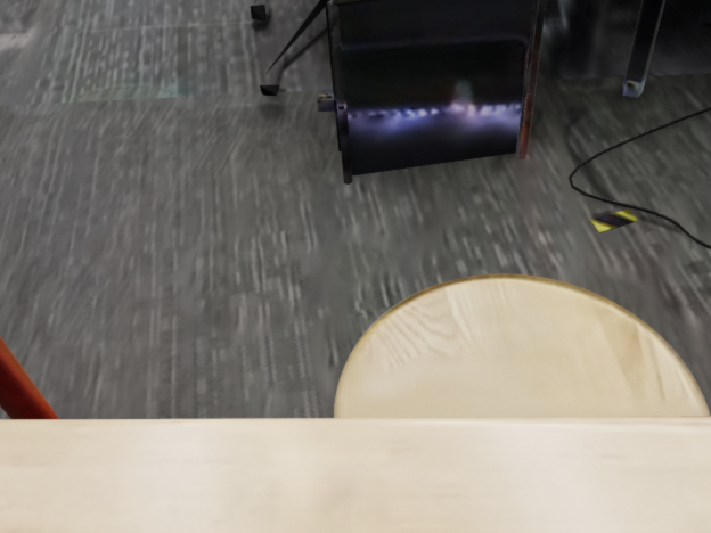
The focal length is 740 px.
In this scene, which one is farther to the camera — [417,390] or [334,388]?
[334,388]

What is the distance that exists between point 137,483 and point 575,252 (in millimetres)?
1580

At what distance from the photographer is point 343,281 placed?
1727 mm

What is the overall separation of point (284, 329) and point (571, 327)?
3.219 ft

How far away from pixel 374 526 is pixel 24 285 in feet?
5.638

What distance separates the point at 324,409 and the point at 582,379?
2.825ft

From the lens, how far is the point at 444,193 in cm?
192.1

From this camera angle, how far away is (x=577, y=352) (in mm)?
708

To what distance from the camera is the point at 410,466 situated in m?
0.290

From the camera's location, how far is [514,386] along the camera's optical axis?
0.685 m

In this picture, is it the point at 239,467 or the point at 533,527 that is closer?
the point at 533,527

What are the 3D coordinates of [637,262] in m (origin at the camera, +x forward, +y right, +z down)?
(1.713, 0.645, -0.009)

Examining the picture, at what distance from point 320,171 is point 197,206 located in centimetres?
34.5

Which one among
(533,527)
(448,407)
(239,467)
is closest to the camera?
(533,527)

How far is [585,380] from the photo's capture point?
26.99 inches

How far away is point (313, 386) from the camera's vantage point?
152.3cm

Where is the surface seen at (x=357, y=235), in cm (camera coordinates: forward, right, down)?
(183.4, 0.4, -7.8)

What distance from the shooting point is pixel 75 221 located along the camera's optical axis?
1.938 meters

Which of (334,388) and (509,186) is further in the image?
(509,186)

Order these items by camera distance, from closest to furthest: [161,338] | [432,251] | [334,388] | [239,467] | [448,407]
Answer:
[239,467], [448,407], [334,388], [161,338], [432,251]

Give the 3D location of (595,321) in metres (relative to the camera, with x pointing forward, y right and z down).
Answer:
(0.733, 0.235, 0.054)

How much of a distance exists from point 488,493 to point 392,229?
1570mm

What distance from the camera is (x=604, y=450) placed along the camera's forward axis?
0.291 metres
